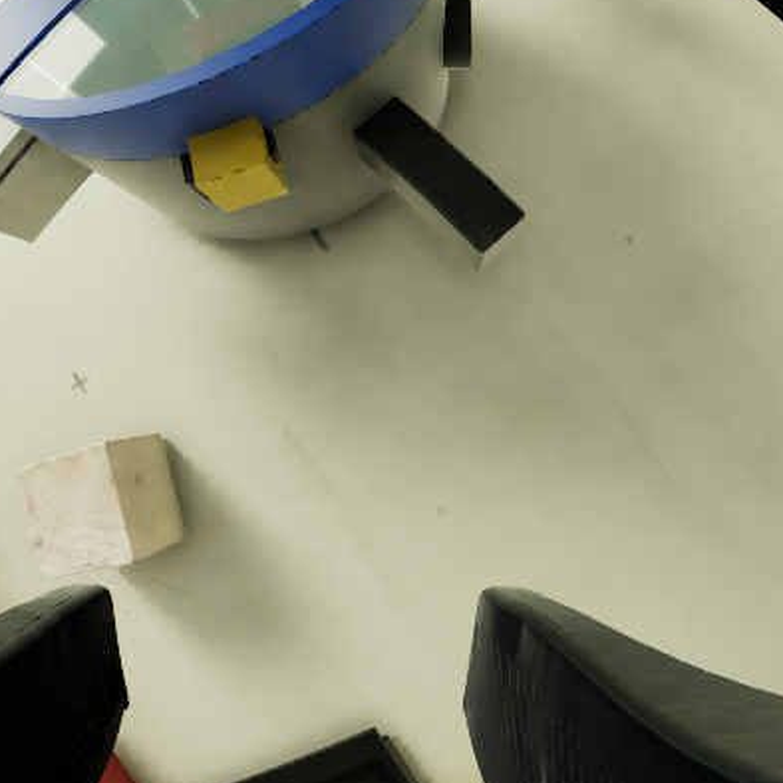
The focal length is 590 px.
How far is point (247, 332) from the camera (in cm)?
20.1
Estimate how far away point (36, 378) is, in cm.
22.2
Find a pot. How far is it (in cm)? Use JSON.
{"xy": [374, 152], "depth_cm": 13.4}
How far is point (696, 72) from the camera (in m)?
0.15
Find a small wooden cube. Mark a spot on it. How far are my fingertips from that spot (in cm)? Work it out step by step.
Where the fingertips would meet: pixel (290, 662), depth ≈ 8.4 cm
Small wooden cube: pixel (98, 489), depth ≈ 17.5 cm
Ahead = object depth − fingertip depth = 17.5 − 8.4 = 9.1 cm
Right of the fingertips ≈ -6.2 cm
Down from the fingertips ≈ -2.3 cm
Distance = √(ahead² + right² + down²) = √(9.1² + (-6.2)² + (-2.3)²) = 11.2 cm
